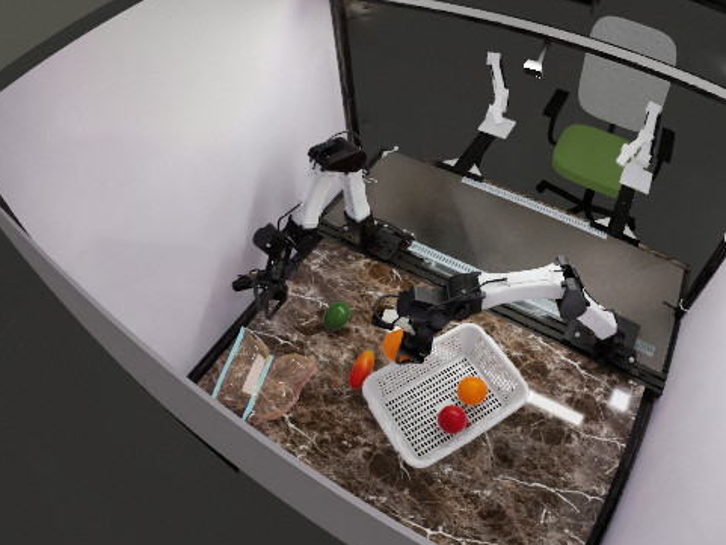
Determine the distance from the point at <548, 269> to the clear zip top bag at <283, 387>.
2.2 feet.
How far away from the viewer does the clear zip top bag at <283, 387> sit?
3.7 feet.
I'm wondering how far the point at <363, 243> is from the point at <346, 165>.
1.2 feet.
Please report the distance between the lens and the point at <361, 409>.
4.0 feet.
Give an estimate of the distance between the point at <509, 200> and the point at <361, 409>.
3.0 feet.
Tell me whether the point at <509, 200> is closer to the camera than the point at <344, 168>.
No.
Find the depth of the point at <346, 165>.
3.9 feet.
